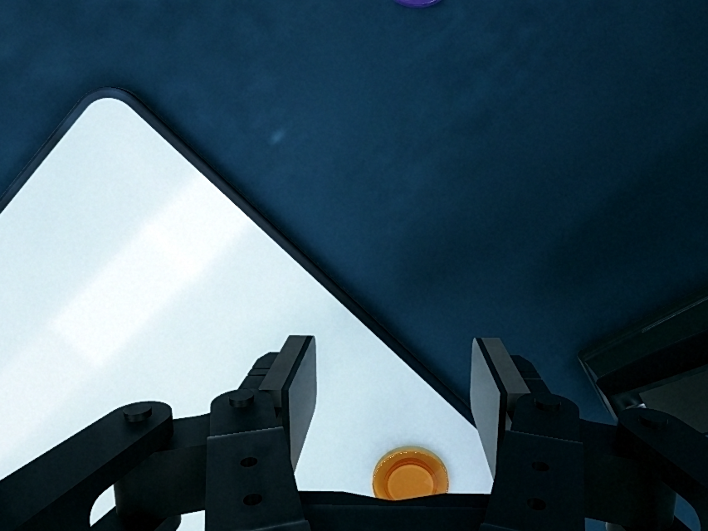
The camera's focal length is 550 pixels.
The surface at [304, 3] lies to the gripper's left.
The surface at [108, 301] lies to the gripper's left.
The surface at [202, 314] lies to the gripper's left.
In the pointing direction, the distance still to close between the jaws and the surface at [108, 301] is 0.06 metres.
The axial distance from the jaws to the surface at [304, 3] is 0.06 metres.
The forward distance from the fingertips along the tool axis to the surface at [202, 314] is 0.06 metres.
